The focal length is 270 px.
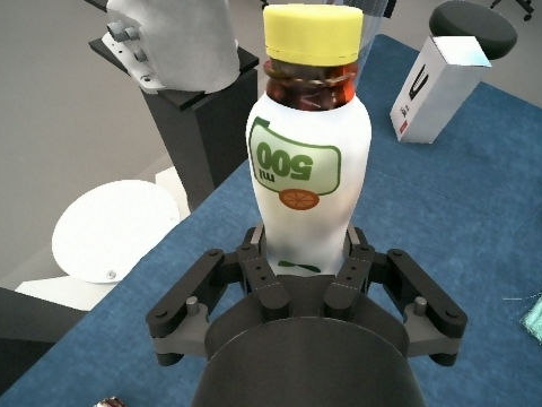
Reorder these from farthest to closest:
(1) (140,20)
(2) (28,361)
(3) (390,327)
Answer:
(2) (28,361) > (1) (140,20) > (3) (390,327)

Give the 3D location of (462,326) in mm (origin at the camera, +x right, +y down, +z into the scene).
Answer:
(78, 50, 100)

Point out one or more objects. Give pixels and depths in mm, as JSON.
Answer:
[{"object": "white cardboard box", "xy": [418, 110], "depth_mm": 341}, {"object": "white bottle", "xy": [306, 196], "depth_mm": 126}]

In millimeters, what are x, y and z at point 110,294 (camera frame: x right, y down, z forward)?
(-150, 86, 276)

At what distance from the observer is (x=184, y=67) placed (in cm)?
38.9

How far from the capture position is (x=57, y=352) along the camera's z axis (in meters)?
0.252

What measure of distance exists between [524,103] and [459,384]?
20.80 inches

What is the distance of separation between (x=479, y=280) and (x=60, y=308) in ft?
2.573

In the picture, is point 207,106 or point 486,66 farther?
point 207,106

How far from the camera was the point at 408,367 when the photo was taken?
0.076m

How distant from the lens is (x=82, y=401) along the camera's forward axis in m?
0.234

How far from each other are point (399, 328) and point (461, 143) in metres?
0.419

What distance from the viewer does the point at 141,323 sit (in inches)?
10.37

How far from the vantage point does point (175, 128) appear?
504 millimetres

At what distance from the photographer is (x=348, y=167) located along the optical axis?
0.121 m

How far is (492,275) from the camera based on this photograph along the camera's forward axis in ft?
0.954

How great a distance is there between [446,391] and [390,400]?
0.852 ft

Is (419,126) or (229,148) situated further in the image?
(229,148)
